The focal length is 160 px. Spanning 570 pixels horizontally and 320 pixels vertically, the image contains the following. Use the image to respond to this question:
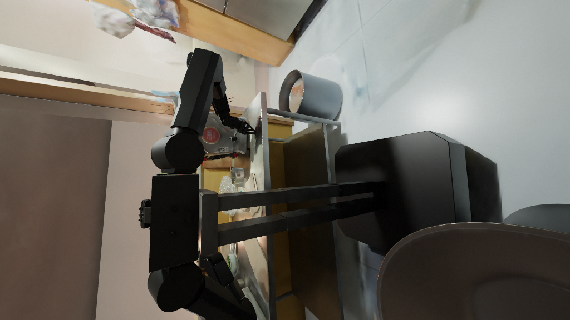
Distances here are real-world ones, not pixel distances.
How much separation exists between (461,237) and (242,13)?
88.32 inches

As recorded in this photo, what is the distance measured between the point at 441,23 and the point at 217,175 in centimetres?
186.3

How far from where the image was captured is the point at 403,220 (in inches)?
31.77

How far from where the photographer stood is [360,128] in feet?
4.240

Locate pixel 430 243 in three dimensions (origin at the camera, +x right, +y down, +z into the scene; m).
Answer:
(0.327, 0.187, 0.371)

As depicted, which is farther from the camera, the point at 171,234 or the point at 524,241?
the point at 171,234

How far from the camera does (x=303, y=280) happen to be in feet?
5.143

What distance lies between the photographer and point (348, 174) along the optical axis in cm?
108.6

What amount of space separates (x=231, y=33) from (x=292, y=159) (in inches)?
62.58

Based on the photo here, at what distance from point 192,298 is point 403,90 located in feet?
4.756

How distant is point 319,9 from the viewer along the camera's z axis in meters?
1.723

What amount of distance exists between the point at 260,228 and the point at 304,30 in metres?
2.273

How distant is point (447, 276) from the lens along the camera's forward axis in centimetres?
41.5

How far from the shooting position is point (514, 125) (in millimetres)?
688

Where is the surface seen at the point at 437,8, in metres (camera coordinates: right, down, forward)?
(0.838, -0.838, 0.908)

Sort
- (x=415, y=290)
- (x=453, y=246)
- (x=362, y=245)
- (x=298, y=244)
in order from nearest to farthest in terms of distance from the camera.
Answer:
(x=453, y=246) < (x=415, y=290) < (x=362, y=245) < (x=298, y=244)

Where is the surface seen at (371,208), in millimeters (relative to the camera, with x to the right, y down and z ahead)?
(420, 238, 805)

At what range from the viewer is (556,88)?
61.0cm

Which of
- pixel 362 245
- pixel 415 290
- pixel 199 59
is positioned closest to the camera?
pixel 415 290

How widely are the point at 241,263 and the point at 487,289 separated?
133.0cm

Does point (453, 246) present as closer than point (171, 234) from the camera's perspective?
Yes

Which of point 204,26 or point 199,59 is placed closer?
point 199,59

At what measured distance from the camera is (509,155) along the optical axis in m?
0.697
